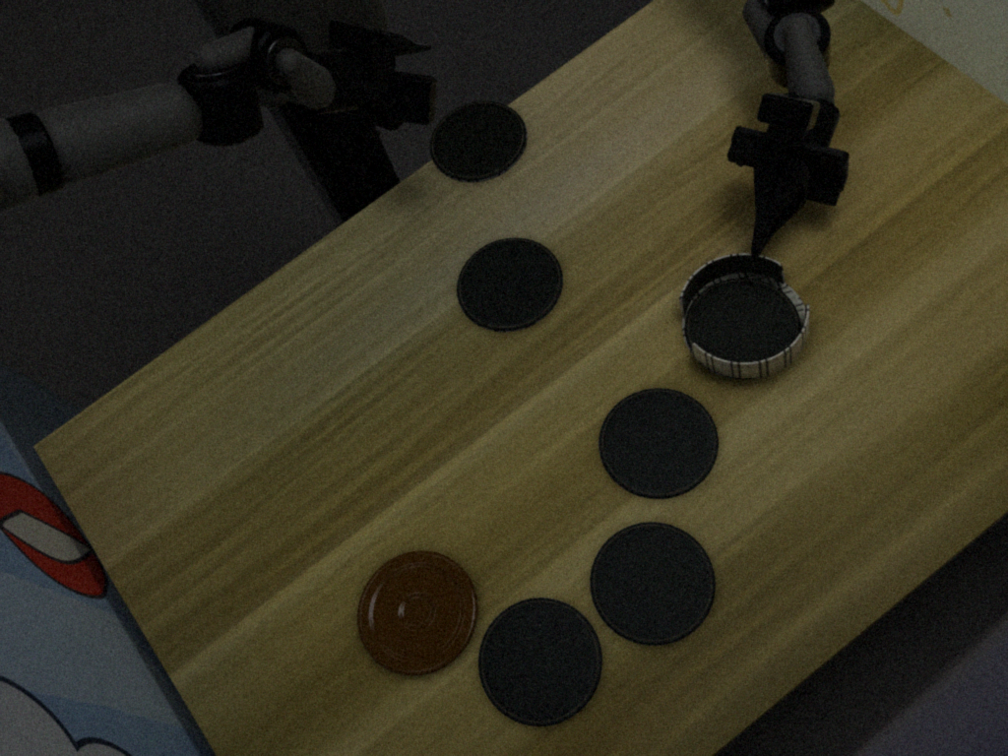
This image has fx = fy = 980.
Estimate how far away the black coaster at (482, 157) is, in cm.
108.2
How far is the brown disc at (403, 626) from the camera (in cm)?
82.6
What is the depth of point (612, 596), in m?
0.82
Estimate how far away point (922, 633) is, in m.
1.46
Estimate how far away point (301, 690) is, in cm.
83.8
